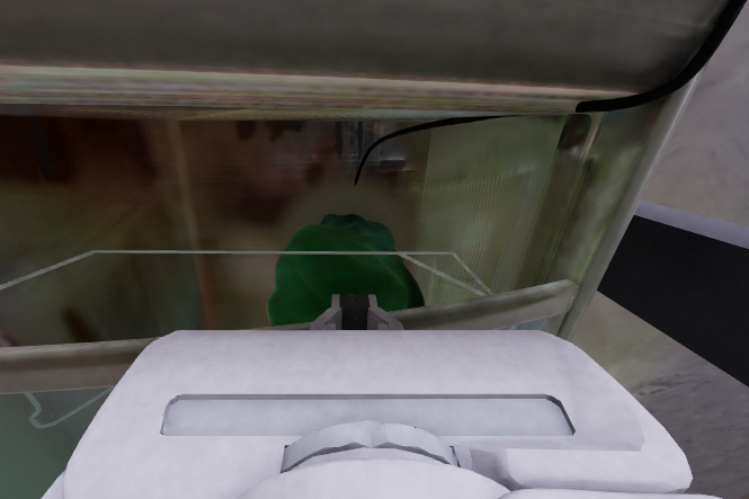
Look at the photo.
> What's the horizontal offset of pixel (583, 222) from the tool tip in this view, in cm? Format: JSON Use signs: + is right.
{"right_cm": 18.9}
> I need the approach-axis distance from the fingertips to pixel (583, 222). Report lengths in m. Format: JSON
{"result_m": 0.057}
